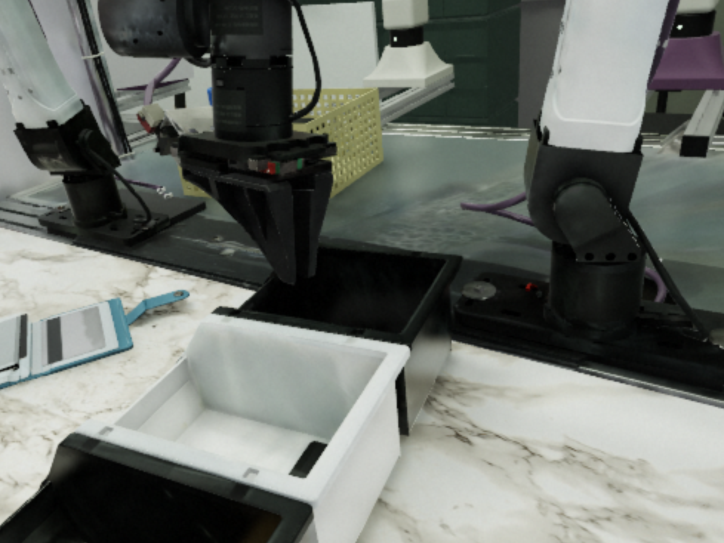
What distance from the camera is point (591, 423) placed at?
0.400 meters

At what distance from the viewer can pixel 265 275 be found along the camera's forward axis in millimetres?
623

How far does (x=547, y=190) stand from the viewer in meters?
0.410

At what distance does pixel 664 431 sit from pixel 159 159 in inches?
36.74

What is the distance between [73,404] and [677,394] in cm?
43.6

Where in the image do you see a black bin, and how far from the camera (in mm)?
[401, 281], 469 mm

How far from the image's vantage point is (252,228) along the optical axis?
17.87 inches

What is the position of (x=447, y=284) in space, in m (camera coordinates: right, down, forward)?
(0.057, 0.009, 0.417)

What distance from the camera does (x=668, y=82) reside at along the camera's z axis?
40.30 inches

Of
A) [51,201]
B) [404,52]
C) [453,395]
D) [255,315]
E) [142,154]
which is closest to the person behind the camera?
[255,315]

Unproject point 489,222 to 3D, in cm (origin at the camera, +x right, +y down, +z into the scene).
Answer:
(14.1, -5.4, 69.1)

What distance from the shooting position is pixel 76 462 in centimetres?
30.1

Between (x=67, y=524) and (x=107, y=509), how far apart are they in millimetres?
45

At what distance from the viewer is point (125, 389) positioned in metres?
0.472

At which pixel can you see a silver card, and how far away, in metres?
[64, 341], 0.535 metres

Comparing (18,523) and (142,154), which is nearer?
(18,523)

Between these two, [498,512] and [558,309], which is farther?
[558,309]

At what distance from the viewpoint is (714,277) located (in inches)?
21.41

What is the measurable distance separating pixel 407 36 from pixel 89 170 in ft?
2.543
